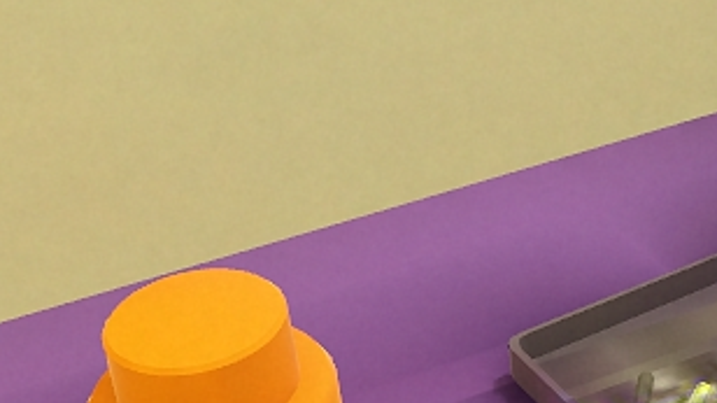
From the camera's viewpoint, is the point at [259, 317] closer in than the point at [552, 392]?
Yes.
Looking at this photo, what's the depth of the point at [117, 345] in inches?
~10.6 inches.
Tell me the distance from the viewpoint to the point at [94, 399]. I need it in inches.
~11.1 inches.
depth from camera for the point at [147, 310]
I need it in inches.
~10.9 inches.
